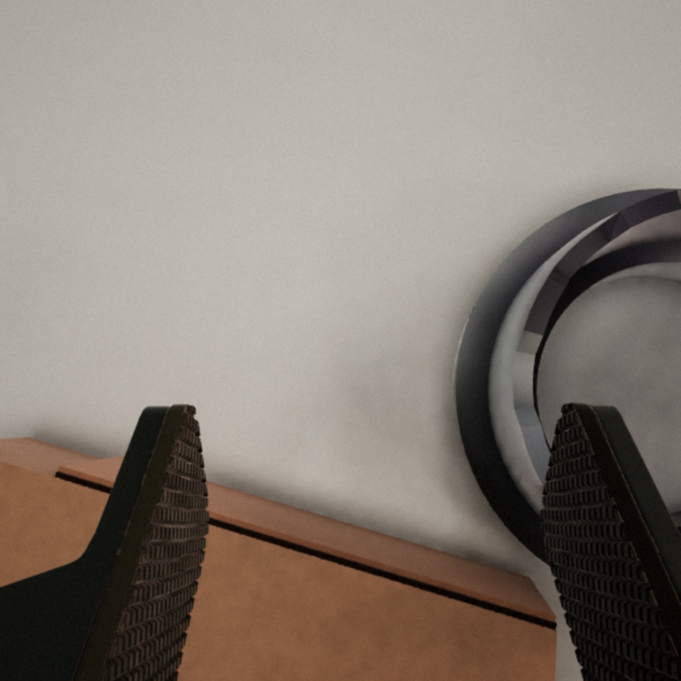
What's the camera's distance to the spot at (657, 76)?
Roughly 250 mm
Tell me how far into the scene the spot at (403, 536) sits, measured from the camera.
Roughly 244 mm
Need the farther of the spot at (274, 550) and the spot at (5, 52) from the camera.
The spot at (5, 52)
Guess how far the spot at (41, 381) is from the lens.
Roughly 260 mm
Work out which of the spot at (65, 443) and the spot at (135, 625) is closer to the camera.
The spot at (135, 625)
